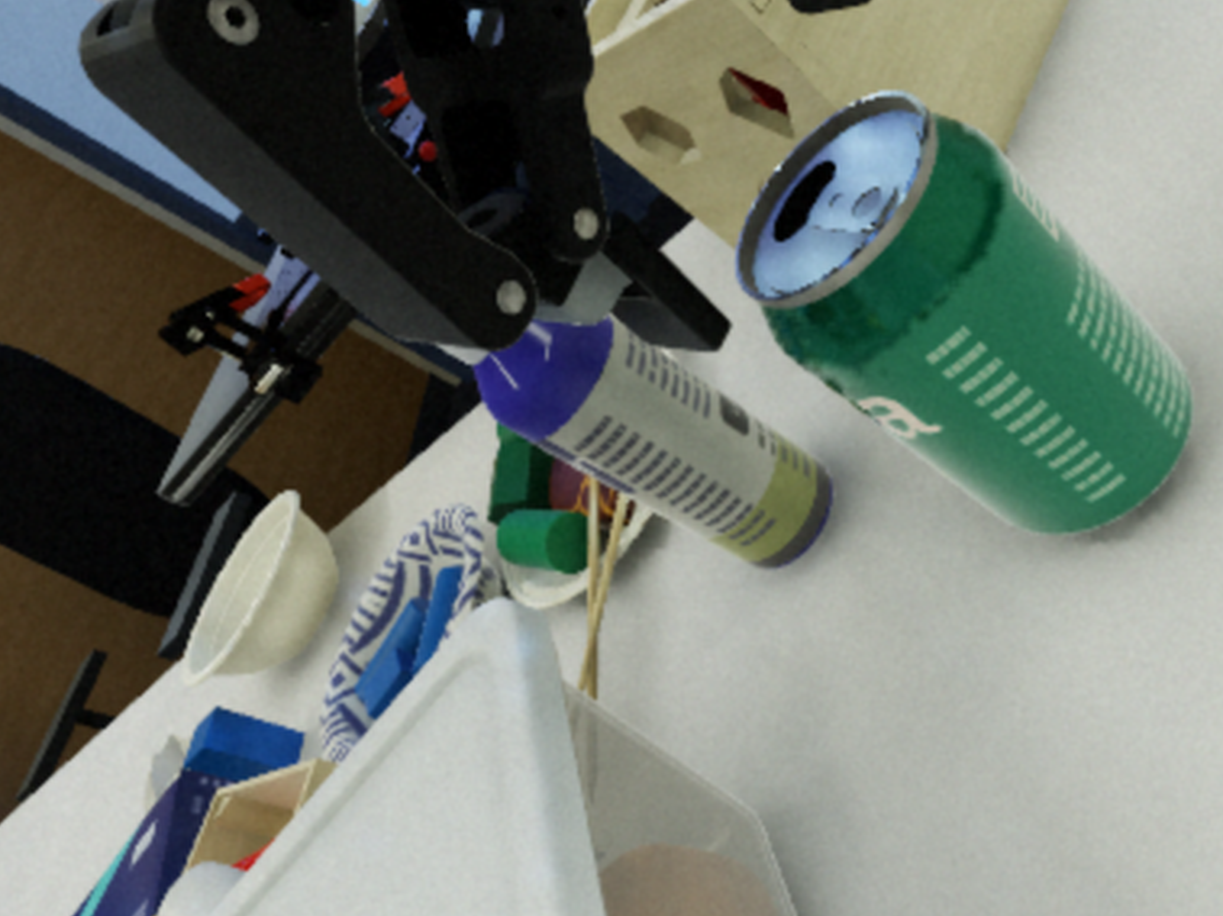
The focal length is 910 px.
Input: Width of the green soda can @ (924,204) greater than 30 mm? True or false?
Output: true
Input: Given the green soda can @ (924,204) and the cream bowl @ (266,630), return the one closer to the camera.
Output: the green soda can
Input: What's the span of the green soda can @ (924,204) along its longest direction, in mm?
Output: 125 mm
